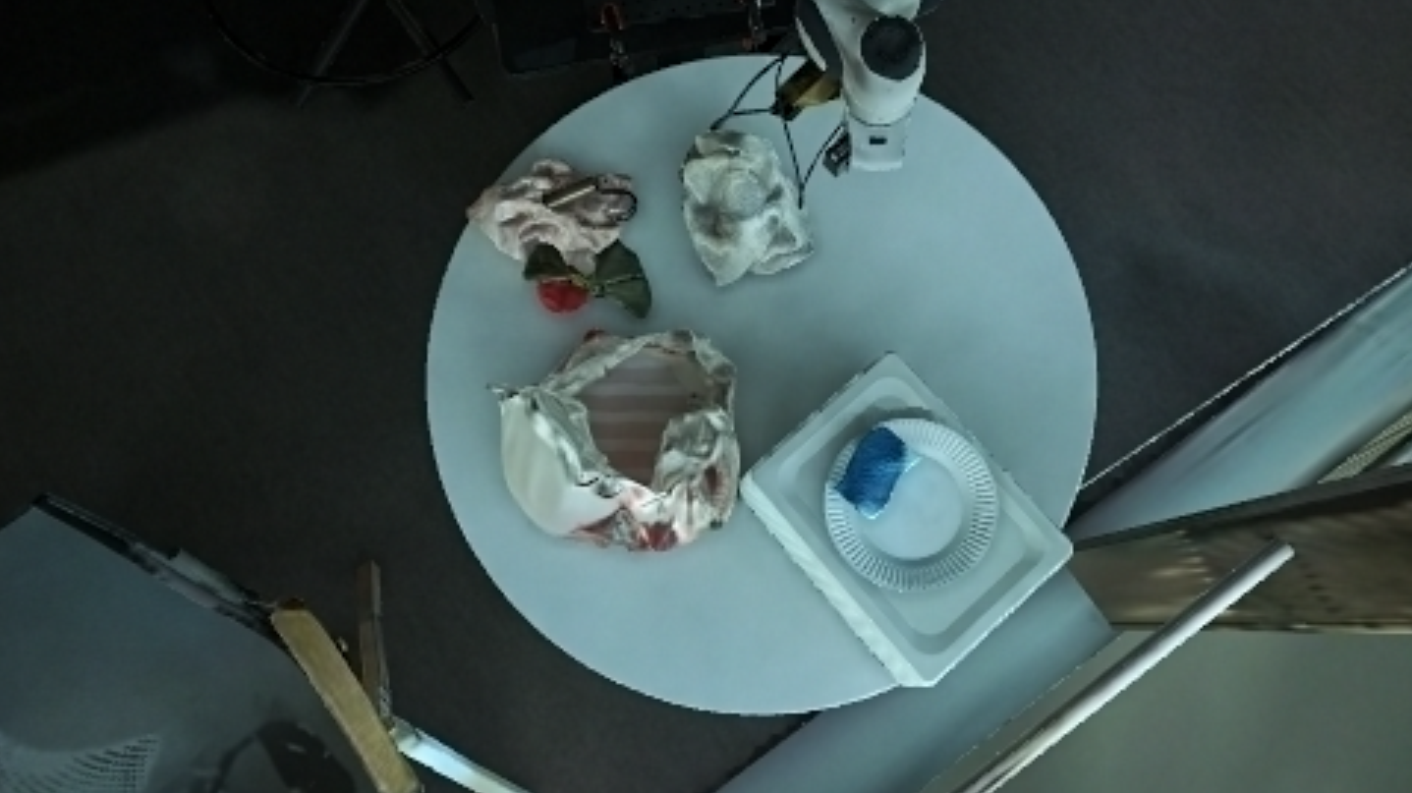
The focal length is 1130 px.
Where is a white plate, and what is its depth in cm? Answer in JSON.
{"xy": [927, 502], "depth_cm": 148.5}
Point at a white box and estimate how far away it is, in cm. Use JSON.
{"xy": [912, 655], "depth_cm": 143.8}
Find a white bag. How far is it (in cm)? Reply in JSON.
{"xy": [641, 446], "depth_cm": 166.6}
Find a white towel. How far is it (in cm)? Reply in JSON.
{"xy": [756, 234], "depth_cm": 166.2}
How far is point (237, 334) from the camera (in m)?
2.50
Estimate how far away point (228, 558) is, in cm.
238.8
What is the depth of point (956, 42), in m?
2.62
